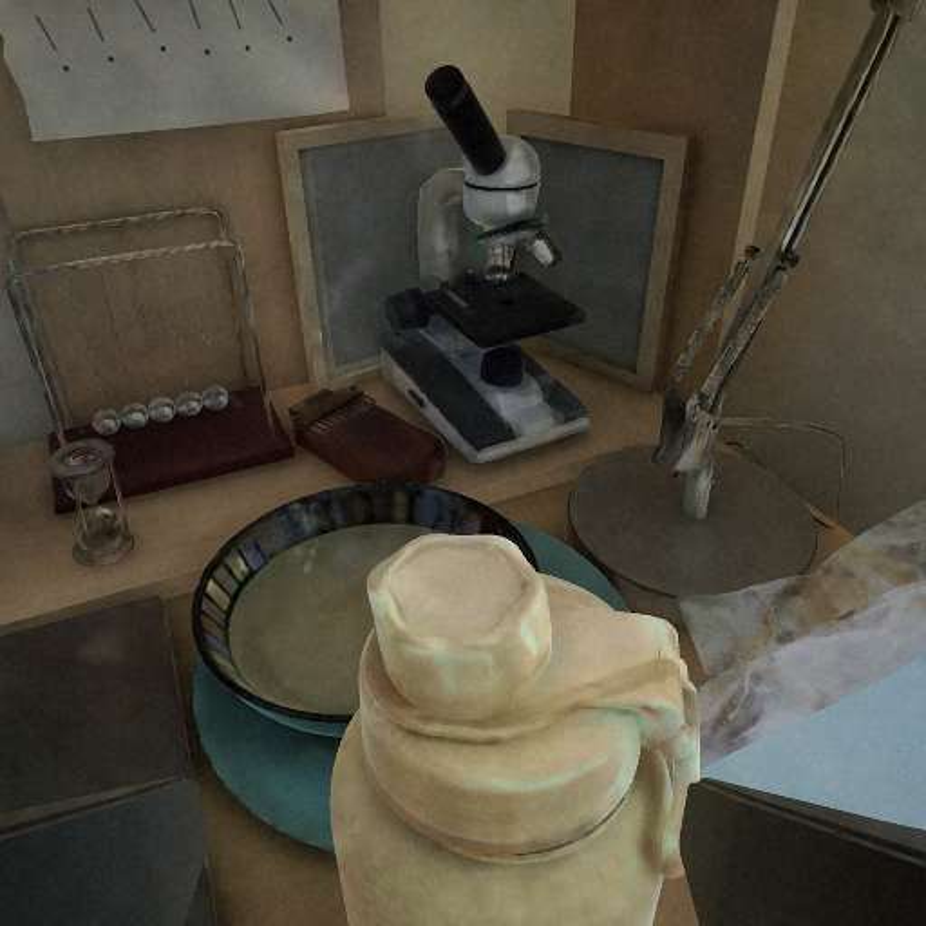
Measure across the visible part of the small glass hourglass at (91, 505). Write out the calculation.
True size: about 8.7 cm
Opposite edges: (77, 441), (105, 565)
Size in pixels = sqrt((105 - 77)^2 + (565 - 441)^2) = 127 px
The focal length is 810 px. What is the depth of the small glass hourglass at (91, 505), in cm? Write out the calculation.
Depth = focal length * true size / size in pixels = 810 * 8.7 / 127 = 55.5 cm
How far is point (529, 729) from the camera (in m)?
0.17
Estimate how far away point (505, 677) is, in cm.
16.8
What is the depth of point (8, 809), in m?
0.40
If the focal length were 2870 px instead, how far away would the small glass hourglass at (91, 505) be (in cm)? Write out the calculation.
Depth = focal length * true size / size in pixels = 2870 * 8.7 / 127 = 196.6 cm
